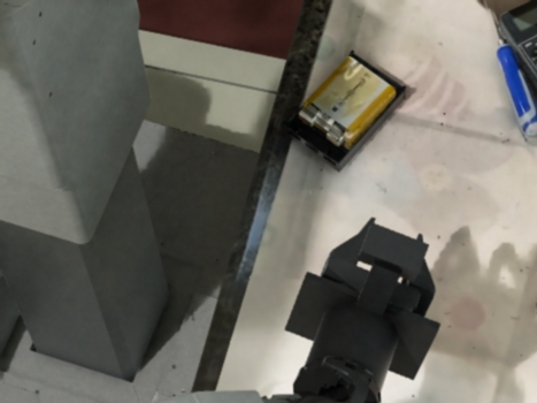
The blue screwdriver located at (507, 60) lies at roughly 5 feet from the camera.
